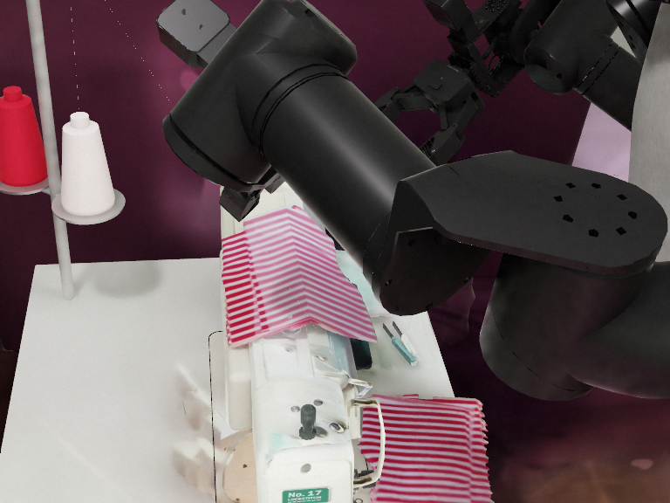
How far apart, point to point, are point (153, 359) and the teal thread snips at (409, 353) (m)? 0.34 m
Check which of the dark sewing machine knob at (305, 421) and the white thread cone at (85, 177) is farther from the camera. the white thread cone
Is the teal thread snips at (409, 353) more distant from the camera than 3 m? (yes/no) no
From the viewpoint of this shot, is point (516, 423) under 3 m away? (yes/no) yes
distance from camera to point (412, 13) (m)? 1.90 m
